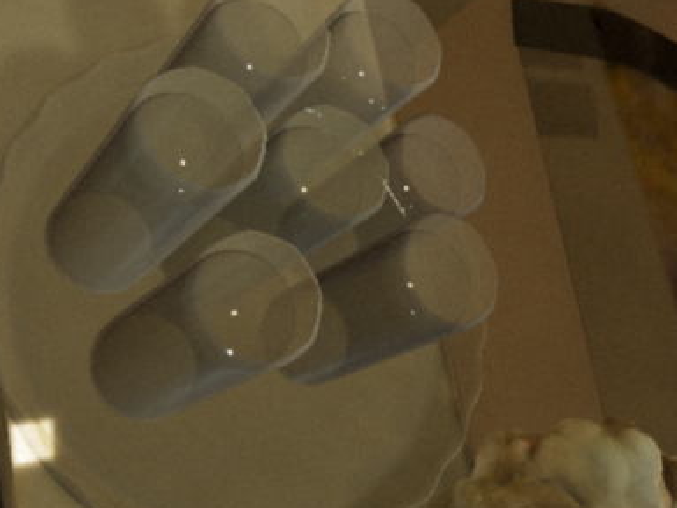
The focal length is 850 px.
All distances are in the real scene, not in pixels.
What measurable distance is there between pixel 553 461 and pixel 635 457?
0.105ft

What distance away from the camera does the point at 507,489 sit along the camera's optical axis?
0.335 m

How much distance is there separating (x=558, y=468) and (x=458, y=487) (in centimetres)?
6.6

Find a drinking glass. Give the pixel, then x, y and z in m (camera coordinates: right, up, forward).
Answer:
(414, 285), at (0.036, -0.015, 0.408)

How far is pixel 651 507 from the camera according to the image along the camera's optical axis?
0.303m

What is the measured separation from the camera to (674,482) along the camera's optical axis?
0.312m

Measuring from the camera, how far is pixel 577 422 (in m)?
0.327

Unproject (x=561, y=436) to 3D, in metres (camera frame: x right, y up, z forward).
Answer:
(0.086, -0.071, 0.329)

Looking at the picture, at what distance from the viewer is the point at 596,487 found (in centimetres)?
31.2

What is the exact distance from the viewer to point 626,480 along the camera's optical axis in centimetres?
30.6

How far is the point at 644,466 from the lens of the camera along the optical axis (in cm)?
30.2

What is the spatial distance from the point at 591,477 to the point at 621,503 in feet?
0.044

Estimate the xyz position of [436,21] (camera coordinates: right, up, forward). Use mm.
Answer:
(232, 546, 1986)

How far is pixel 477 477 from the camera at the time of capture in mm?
369
